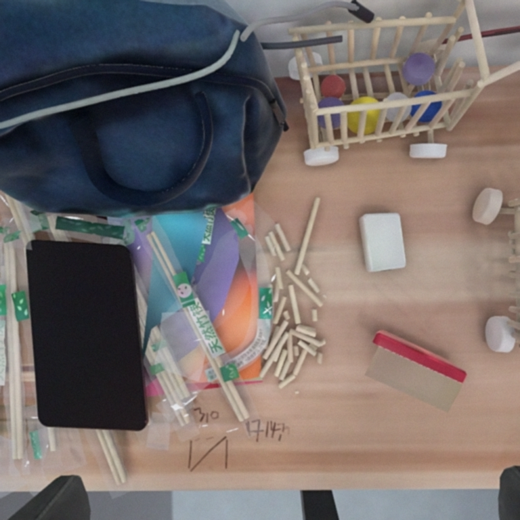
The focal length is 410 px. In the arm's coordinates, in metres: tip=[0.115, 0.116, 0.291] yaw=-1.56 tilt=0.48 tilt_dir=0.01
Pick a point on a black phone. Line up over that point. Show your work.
Black phone: pixel (77, 347)
Going straight down, the gripper lands at: (281, 329)
Error right in the picture ~ -0.188 m
Error up in the picture ~ -0.010 m
Picture right, in the arm's axes = (cos(yaw), sin(yaw)) = (cos(-1.56), sin(-1.56)) = (0.011, -1.000)
Picture up, in the arm's axes = (-sin(yaw), cos(yaw)) = (1.000, 0.011)
Move = error right * picture right + error up * picture up = -0.188 * (0.011, -1.000) + (-0.010) * (1.000, 0.011) = (-0.012, 0.188) m
Target = tip + move = (0.115, 0.116) + (-0.012, 0.188) = (0.103, 0.304) m
Length of the move = sqrt((-0.012)**2 + 0.188**2) = 0.188 m
Lined up already (within 0.02 m)? 0.188 >= 0.02, so no
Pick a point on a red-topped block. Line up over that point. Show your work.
Red-topped block: pixel (432, 386)
Going straight down, the gripper lands at: (281, 329)
Error right in the picture ~ 0.126 m
Error up in the picture ~ -0.049 m
Picture right, in the arm's axes = (cos(yaw), sin(yaw)) = (cos(-1.56), sin(-1.56)) = (0.011, -1.000)
Picture up, in the arm's axes = (-sin(yaw), cos(yaw)) = (1.000, 0.011)
Move = error right * picture right + error up * picture up = 0.126 * (0.011, -1.000) + (-0.049) * (1.000, 0.011) = (-0.048, -0.127) m
Target = tip + move = (0.115, 0.116) + (-0.048, -0.127) = (0.067, -0.011) m
Length of the move = sqrt((-0.048)**2 + (-0.127)**2) = 0.136 m
Lined up already (within 0.02 m)? 0.136 >= 0.02, so no
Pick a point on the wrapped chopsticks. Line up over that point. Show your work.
Wrapped chopsticks: pixel (112, 474)
Going straight down, the gripper lands at: (281, 329)
Error right in the picture ~ -0.160 m
Error up in the picture ~ -0.129 m
Picture right, in the arm's axes = (cos(yaw), sin(yaw)) = (cos(-1.56), sin(-1.56)) = (0.011, -1.000)
Picture up, in the arm's axes = (-sin(yaw), cos(yaw)) = (1.000, 0.011)
Move = error right * picture right + error up * picture up = -0.160 * (0.011, -1.000) + (-0.129) * (1.000, 0.011) = (-0.131, 0.159) m
Target = tip + move = (0.115, 0.116) + (-0.131, 0.159) = (-0.016, 0.275) m
Length of the move = sqrt((-0.131)**2 + 0.159**2) = 0.206 m
Lined up already (within 0.02 m)? 0.206 >= 0.02, so no
